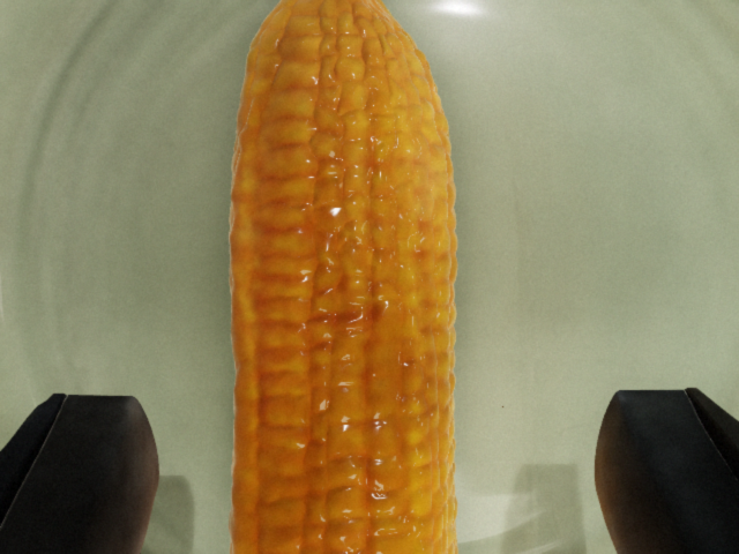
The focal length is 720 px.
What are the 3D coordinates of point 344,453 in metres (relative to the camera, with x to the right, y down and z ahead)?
(-0.004, 0.027, 0.111)

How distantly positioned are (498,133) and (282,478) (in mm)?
81

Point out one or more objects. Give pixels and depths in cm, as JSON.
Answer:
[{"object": "corn", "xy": [340, 290], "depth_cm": 11.2}]

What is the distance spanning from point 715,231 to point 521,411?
0.055m

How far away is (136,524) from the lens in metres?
0.094

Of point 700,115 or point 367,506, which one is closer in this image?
point 367,506

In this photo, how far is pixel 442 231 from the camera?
0.391 feet

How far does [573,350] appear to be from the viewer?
0.148 m

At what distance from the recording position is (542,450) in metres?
0.150

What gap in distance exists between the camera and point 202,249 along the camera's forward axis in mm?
150

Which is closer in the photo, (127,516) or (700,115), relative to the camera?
(127,516)

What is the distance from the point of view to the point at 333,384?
11.2 cm

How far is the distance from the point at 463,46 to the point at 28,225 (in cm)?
9.6

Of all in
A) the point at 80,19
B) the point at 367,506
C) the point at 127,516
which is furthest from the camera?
the point at 80,19

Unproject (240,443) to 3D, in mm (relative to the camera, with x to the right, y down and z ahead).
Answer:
(-21, 27, 115)

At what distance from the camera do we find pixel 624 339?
148 millimetres

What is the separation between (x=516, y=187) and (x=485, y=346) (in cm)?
3.3

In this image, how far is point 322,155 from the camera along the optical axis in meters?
0.113
